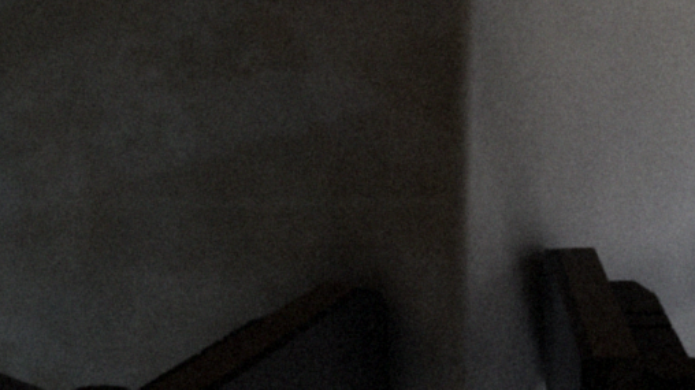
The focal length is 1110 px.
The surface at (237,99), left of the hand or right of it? left
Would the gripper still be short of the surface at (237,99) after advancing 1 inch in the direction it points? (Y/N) N.
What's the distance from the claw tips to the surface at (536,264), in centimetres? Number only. 1.5
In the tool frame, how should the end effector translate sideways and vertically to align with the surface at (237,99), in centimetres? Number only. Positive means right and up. -3.2, 3.0
